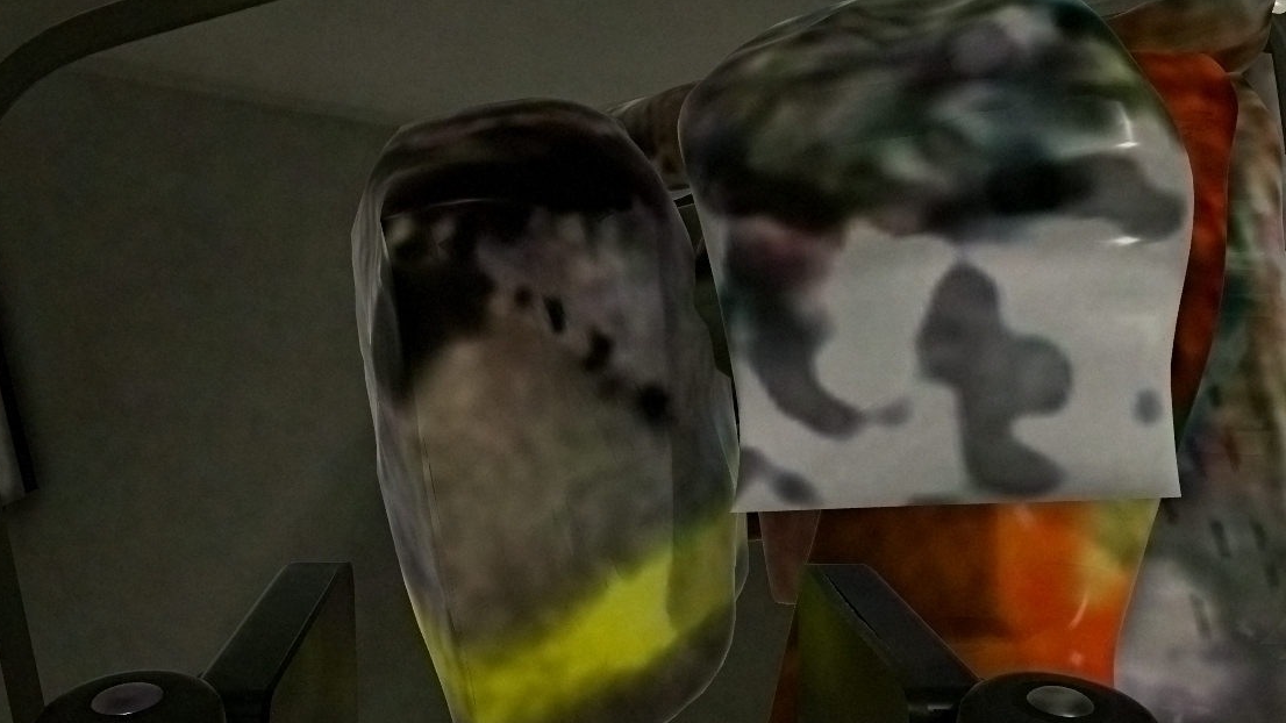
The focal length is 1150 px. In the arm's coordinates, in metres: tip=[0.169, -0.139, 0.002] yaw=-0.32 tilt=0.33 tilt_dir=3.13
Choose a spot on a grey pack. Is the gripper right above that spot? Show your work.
Grey pack: at (523, 405)
Where the gripper would land: (604, 602)
Gap right in the picture ≈ -0.008 m
Gap up in the picture ≈ 0.024 m
Picture right, in the arm's axes = (cos(yaw), sin(yaw)) = (cos(-0.32), sin(-0.32)) = (0.949, -0.315)
Picture up, in the arm's axes = (-sin(yaw), cos(yaw)) = (0.315, 0.949)
Move = gap right × picture right + gap up × picture up = -0.008 × (0.949, -0.315) + 0.024 × (0.315, 0.949) = (0.000, 0.025) m
New position = tip + move = (0.169, -0.139) + (0.000, 0.025) = (0.169, -0.114) m
Length of the move = √(0.000² + 0.025²) = 0.025 m
Lined up (within 0.02 m)? 0.025 ≥ 0.02, so no
